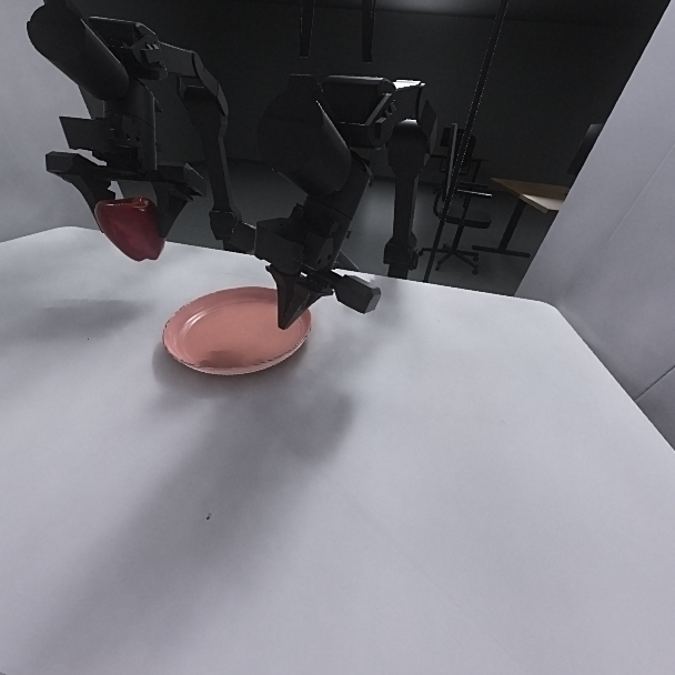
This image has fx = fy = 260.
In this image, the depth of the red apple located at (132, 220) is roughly 38.1 cm.
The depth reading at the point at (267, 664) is 17.1 cm.
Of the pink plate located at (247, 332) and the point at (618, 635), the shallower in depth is the point at (618, 635).
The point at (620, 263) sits 40.6 cm from the camera.
